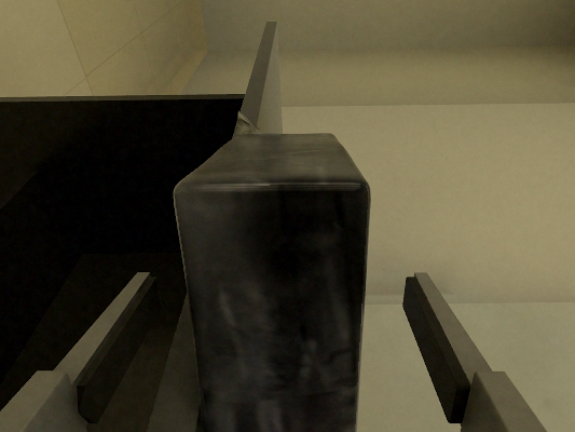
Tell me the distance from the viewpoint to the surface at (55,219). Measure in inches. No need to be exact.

It's about 26 in away.

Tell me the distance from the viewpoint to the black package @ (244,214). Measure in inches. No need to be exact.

It's about 4 in away.

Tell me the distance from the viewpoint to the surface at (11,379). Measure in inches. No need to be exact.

It's about 22 in away.

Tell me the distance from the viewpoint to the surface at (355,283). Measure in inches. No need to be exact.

It's about 4 in away.

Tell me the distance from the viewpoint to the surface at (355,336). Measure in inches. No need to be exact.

It's about 4 in away.

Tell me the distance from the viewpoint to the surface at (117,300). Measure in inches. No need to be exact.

It's about 4 in away.

